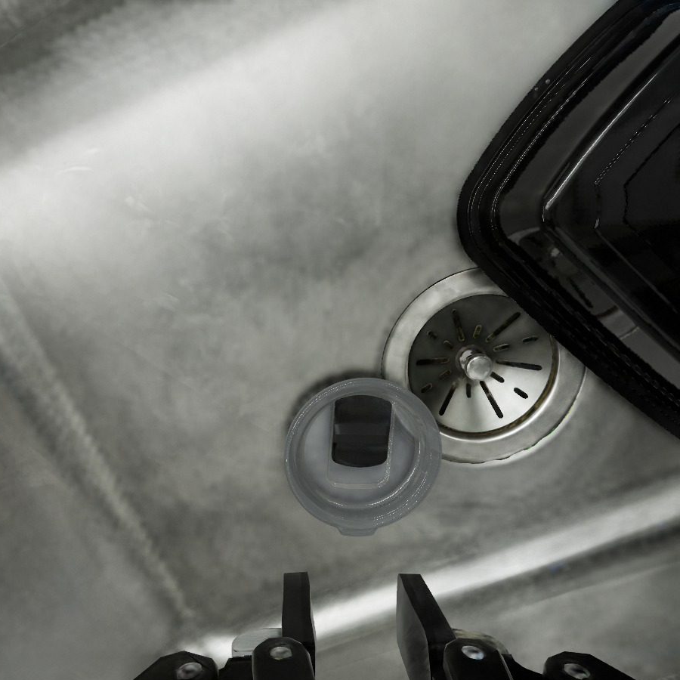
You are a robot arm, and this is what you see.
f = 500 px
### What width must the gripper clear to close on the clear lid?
3.5 inches.

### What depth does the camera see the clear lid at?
11.5 inches.

